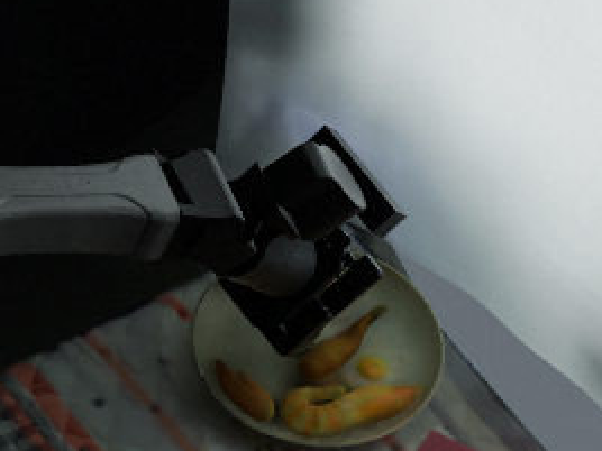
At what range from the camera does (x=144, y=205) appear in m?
3.951

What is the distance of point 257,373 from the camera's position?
4220mm

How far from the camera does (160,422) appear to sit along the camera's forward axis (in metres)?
4.188

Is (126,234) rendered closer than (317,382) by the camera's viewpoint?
Yes

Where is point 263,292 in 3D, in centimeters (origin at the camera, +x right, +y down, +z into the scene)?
(-2.8, 5.1, 412.8)

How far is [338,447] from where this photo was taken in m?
4.159

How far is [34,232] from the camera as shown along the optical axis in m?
3.924

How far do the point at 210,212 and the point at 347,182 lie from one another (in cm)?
12.5

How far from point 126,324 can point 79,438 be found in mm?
119

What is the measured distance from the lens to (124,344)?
166.65 inches

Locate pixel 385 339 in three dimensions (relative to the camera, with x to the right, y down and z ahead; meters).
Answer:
(0.066, 0.090, 4.251)

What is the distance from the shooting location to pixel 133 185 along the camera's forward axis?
396.1 centimetres

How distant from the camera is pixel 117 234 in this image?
3.960 metres

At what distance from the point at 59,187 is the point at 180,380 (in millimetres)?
332

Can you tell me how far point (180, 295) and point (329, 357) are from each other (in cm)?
14.0
